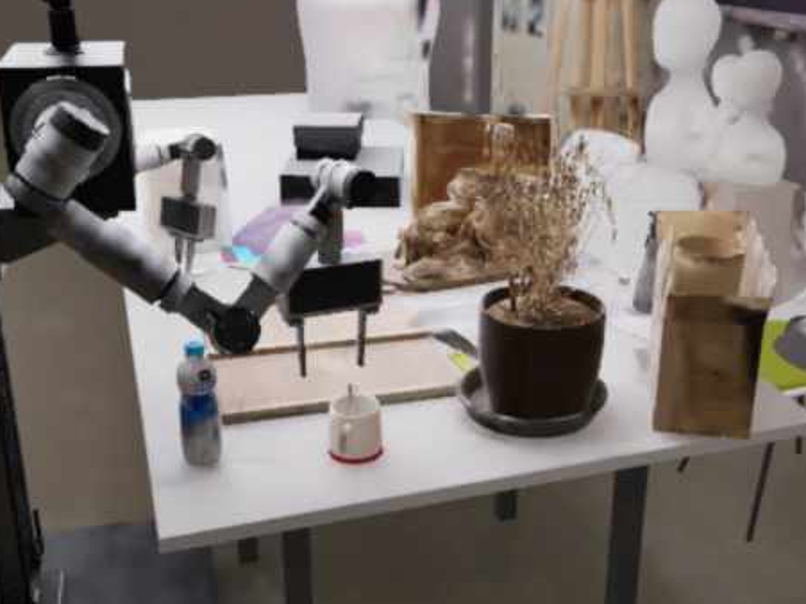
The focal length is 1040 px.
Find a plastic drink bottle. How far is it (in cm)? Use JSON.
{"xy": [195, 376], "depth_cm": 162.0}
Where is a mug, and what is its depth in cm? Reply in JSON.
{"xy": [367, 436], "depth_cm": 168.9}
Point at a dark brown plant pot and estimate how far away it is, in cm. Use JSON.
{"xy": [551, 327], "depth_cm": 172.4}
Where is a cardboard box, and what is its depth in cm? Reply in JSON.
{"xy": [722, 363], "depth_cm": 174.9}
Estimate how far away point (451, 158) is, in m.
2.60
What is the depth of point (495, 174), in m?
2.54
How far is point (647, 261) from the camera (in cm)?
230.8
